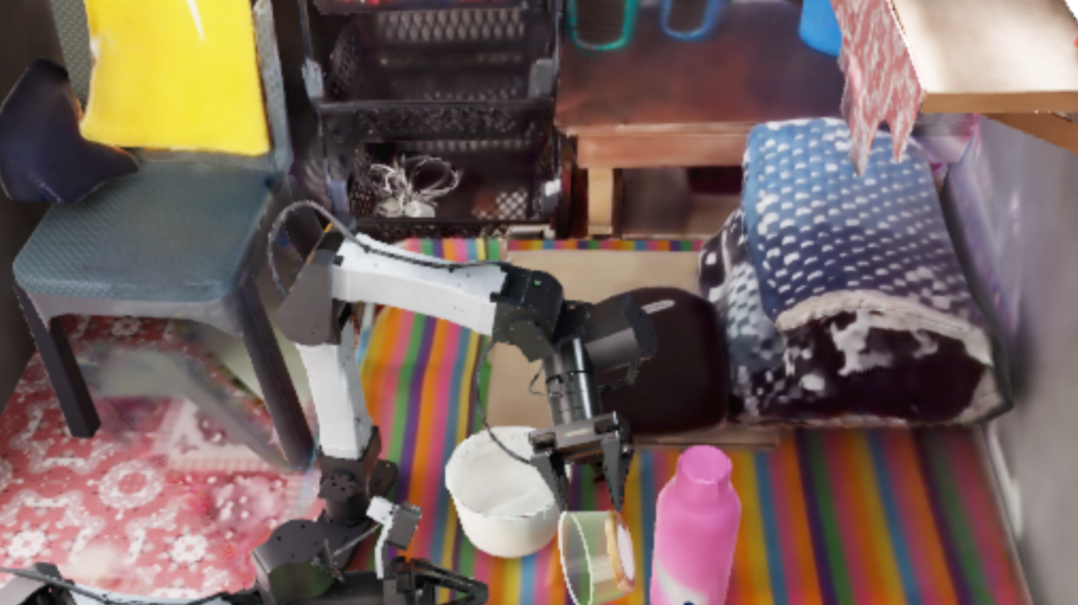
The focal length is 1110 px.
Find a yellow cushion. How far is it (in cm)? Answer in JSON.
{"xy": [162, 54], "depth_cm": 185.2}
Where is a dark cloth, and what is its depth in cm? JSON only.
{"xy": [37, 171], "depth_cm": 188.7}
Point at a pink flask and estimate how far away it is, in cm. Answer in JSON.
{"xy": [697, 559], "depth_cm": 128.4}
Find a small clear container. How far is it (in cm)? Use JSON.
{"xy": [591, 540], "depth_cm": 114.5}
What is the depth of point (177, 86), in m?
1.893
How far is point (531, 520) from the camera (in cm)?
141.6
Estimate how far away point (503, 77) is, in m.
2.002
